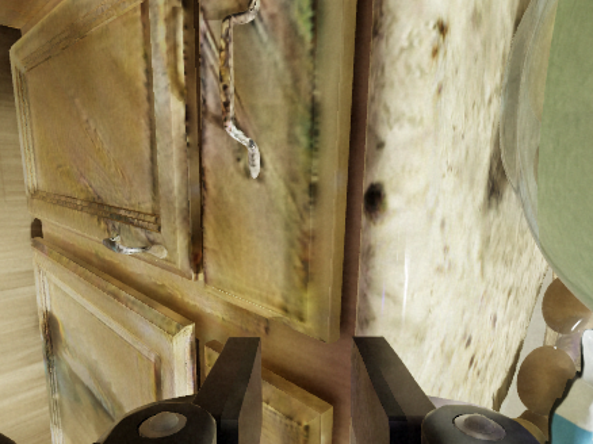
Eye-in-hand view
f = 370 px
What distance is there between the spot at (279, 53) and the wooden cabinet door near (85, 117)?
37 cm.

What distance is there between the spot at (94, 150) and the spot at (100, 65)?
10 cm.

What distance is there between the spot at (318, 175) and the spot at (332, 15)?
8 cm.

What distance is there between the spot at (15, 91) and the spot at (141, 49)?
47 cm.

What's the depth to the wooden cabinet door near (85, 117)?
48 cm.

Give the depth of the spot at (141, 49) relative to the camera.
36 cm.

